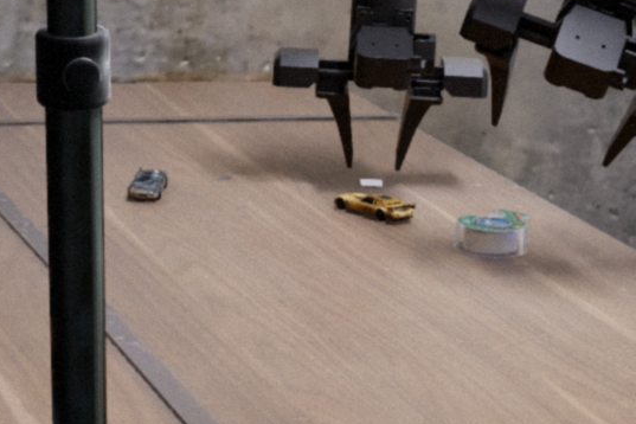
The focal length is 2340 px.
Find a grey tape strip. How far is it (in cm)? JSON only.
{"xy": [122, 338], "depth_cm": 154.5}
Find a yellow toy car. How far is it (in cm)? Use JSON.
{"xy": [398, 209], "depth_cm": 192.1}
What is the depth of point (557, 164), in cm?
269.7
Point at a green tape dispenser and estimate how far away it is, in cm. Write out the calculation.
Location: (503, 229)
Endpoints: (456, 230), (530, 235)
Size in pixels = sqrt((530 - 456)**2 + (235 - 230)**2) = 74 px
Physical size ~ 5.9 cm
Distance = focal length * physical size / size in pixels = 2340 * 5.9 / 74 = 186.6 cm
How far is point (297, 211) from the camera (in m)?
1.951
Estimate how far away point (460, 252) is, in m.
1.831
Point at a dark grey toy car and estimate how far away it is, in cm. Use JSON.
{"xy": [143, 190], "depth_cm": 195.9}
